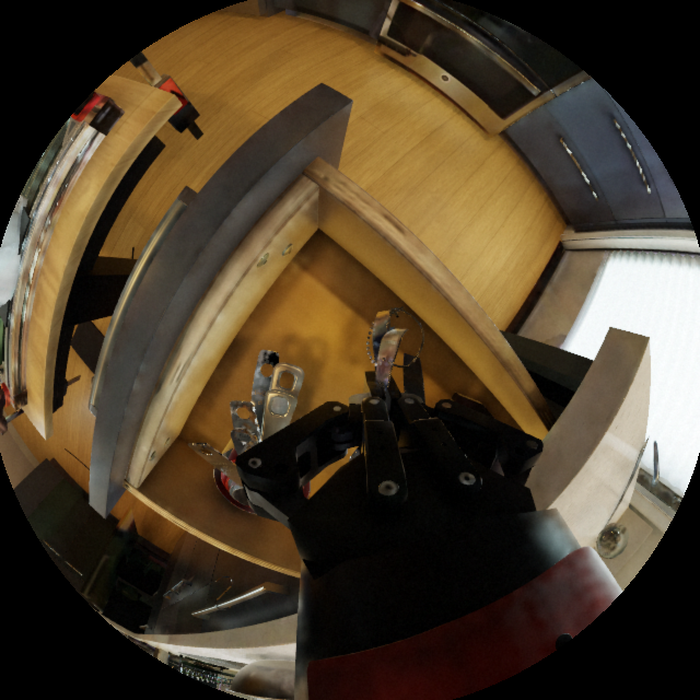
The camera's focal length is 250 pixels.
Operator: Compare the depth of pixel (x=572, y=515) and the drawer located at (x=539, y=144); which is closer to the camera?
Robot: pixel (x=572, y=515)
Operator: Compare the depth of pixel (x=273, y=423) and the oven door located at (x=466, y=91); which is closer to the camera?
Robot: pixel (x=273, y=423)
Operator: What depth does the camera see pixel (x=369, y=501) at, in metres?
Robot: 0.063
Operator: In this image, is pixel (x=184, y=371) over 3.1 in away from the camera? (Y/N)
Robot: Y
